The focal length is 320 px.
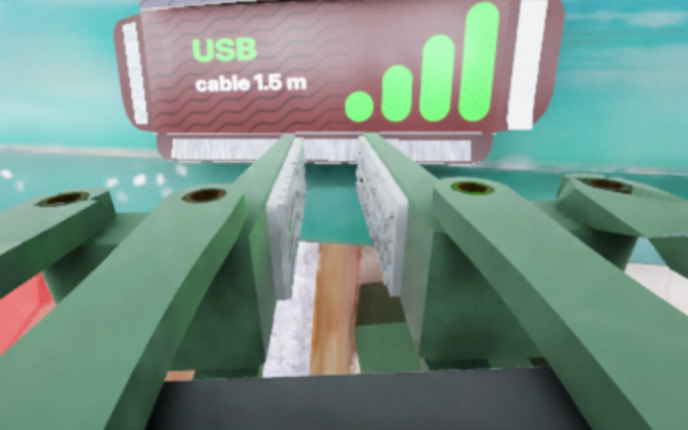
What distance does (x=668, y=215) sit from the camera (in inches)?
1.56

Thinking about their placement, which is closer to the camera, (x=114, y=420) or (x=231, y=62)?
(x=114, y=420)

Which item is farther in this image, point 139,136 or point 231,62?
point 139,136

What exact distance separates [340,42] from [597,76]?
144 mm

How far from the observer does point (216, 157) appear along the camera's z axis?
146 millimetres

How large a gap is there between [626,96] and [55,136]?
351 mm

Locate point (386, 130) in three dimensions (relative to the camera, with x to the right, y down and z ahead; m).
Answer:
(0.018, -0.038, 0.140)

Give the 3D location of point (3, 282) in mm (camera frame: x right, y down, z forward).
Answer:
(-34, 7, 30)

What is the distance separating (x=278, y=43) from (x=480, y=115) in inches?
3.60

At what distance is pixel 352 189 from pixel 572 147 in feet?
0.408

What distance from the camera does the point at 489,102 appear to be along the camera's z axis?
133 mm

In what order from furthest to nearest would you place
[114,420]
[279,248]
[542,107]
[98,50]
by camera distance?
[98,50]
[542,107]
[279,248]
[114,420]

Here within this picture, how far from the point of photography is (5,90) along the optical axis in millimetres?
207

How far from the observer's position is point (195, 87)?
14.2 centimetres

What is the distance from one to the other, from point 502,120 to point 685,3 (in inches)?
5.12

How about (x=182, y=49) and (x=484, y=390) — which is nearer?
(x=484, y=390)

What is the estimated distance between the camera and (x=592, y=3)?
0.170m

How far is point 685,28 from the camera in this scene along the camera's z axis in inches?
6.61

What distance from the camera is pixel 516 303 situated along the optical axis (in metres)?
0.028

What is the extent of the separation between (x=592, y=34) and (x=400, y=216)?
19.1 centimetres

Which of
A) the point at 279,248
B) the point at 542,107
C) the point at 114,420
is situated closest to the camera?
the point at 114,420

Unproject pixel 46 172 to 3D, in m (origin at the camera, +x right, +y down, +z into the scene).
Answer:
(-0.206, -0.030, 0.210)

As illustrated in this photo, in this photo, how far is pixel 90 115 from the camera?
204 millimetres
